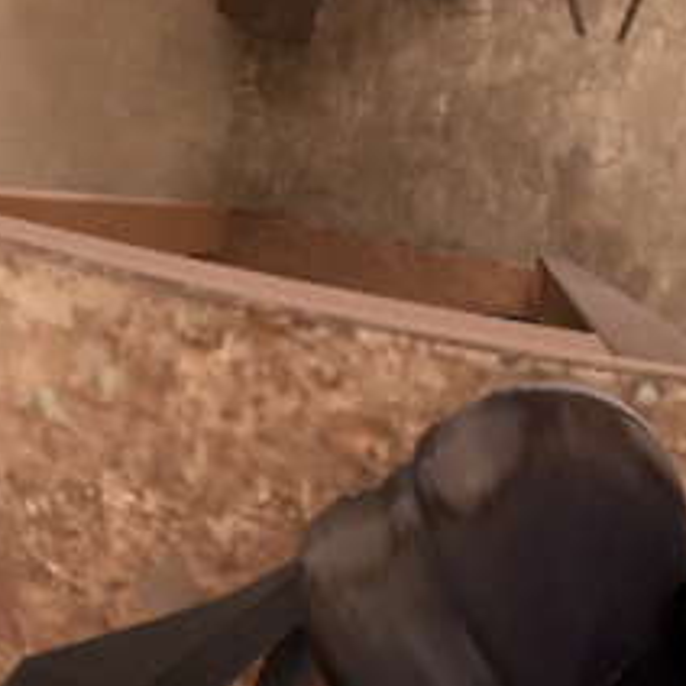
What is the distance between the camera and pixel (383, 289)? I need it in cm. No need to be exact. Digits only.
65
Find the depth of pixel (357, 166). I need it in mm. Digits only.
844
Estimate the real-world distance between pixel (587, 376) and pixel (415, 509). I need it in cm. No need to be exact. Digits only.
5
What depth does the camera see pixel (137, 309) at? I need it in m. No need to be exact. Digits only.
0.20
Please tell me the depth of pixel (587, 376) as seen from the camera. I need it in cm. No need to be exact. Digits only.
18
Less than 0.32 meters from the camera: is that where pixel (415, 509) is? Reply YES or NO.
YES.
